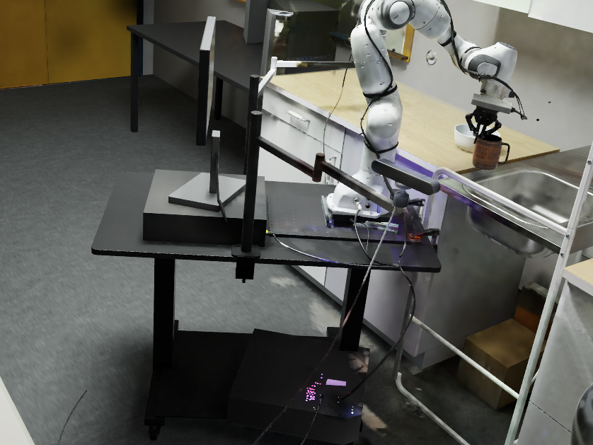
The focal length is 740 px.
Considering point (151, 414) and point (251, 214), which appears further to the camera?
point (151, 414)

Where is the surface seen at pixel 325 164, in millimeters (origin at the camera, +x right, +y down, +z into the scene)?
(73, -148, 1875)

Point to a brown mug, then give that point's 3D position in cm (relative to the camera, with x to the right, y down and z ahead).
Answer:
(492,147), at (68.3, -26.2, 256.2)

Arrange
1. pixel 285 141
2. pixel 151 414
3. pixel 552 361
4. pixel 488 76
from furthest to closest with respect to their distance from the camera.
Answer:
pixel 285 141
pixel 151 414
pixel 488 76
pixel 552 361

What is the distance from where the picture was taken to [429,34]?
2345 mm

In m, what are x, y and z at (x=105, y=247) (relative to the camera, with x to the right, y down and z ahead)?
(-0.581, 0.075, 2.234)

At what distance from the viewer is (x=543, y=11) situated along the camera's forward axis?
2.975 meters

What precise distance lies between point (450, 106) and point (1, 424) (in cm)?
242.3

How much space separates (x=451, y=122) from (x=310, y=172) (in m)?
1.402

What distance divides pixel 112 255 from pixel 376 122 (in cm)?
90.7

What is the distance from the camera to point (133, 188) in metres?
2.624

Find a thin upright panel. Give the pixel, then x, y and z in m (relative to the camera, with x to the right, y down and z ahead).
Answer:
(206, 57), at (-0.263, -0.481, 2.136)

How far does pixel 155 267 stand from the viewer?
8.390ft

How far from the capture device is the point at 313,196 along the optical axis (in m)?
2.713

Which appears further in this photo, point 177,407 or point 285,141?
point 285,141

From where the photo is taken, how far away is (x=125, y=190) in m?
2.602

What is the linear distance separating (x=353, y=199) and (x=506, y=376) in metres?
0.973

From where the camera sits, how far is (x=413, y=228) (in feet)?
8.276

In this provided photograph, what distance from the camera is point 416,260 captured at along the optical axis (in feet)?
7.704
